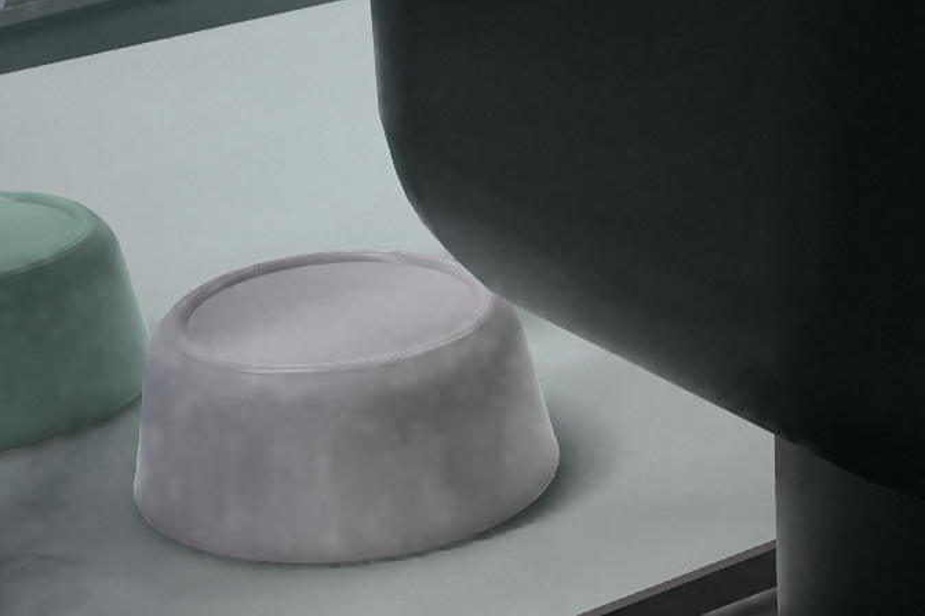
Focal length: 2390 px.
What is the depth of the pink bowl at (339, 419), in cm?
62.4
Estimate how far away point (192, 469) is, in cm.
60.8
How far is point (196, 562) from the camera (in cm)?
60.5
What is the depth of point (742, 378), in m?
0.298
